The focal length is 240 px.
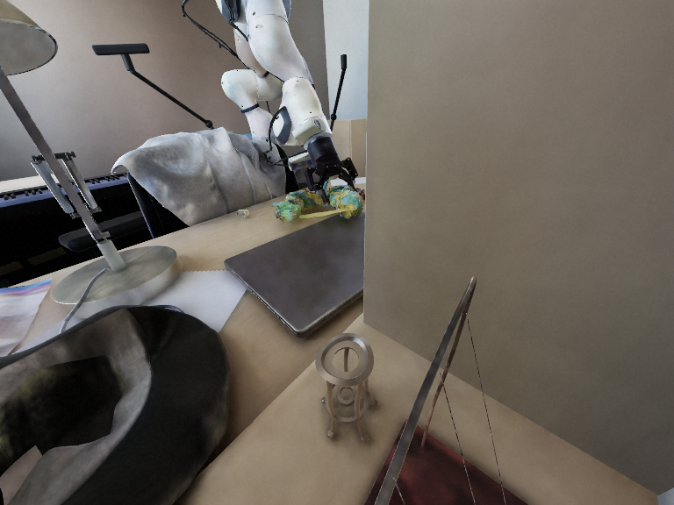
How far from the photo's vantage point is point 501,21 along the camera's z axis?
116mm

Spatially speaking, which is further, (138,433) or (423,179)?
(138,433)

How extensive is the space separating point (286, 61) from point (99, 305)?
0.733 metres

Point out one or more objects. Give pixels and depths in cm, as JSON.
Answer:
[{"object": "dark grey laptop", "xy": [308, 259], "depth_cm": 42.7}, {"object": "white sheet", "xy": [186, 295], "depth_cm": 38.6}, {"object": "stand", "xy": [344, 381], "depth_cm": 15.7}, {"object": "silver desk lamp", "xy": [28, 45], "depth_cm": 40.1}, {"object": "grey cloth", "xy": [188, 188], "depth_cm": 62.7}]

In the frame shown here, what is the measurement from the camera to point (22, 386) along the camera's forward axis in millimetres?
207

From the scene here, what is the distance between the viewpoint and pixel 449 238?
17.8 cm

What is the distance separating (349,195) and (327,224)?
8.9 cm

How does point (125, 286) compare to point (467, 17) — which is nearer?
point (467, 17)

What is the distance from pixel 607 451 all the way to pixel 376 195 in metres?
0.250

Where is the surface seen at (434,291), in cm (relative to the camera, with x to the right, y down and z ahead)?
(8.6, 3.4, 20.7)

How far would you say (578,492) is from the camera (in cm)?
16.1

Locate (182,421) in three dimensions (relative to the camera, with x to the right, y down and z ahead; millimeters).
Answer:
(-128, 140, 195)

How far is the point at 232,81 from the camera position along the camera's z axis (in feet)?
3.074

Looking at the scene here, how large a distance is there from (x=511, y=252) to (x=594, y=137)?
0.070 m

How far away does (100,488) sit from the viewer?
0.509 ft

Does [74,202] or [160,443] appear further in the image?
[74,202]

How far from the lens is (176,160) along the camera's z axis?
0.606 metres

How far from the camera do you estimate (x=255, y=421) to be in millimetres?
209
